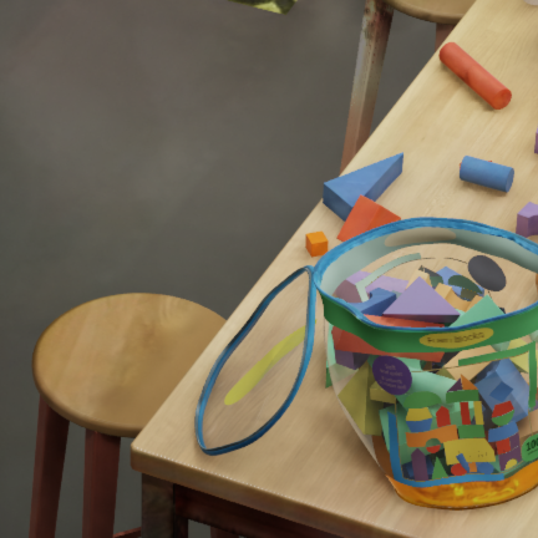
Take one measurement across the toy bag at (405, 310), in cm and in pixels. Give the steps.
Real span ≈ 33.1 cm
Endpoints: (371, 455), (428, 216)
Span in the image = √((428 − 371)² + (455 − 216)²) = 246 px
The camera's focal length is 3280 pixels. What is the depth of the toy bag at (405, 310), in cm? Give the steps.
Depth = focal length × real span ÷ span in the image = 3280 × 33.1 ÷ 246 = 441.3 cm
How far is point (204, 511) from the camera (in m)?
4.454
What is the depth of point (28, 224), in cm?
645.5
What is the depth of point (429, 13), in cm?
593.2
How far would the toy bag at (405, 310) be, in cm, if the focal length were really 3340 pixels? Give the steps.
Depth = focal length × real span ÷ span in the image = 3340 × 33.1 ÷ 246 = 449.4 cm
